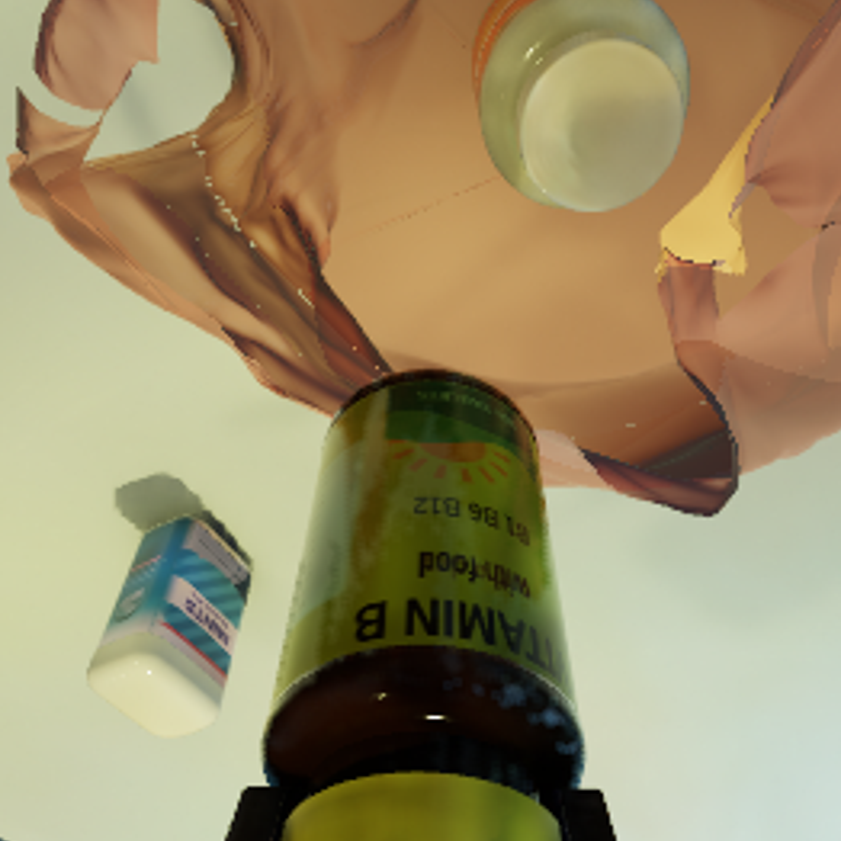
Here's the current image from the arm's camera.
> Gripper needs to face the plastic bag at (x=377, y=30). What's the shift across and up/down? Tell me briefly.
The offset is 0.7 in left and 5.8 in up.
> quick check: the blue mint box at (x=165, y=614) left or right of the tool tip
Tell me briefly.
For the blue mint box at (x=165, y=614), it's left.
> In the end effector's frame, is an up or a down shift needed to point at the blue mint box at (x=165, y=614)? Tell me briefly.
Go down.
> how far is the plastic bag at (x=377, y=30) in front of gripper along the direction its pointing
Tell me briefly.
I'd say 7.0 in.
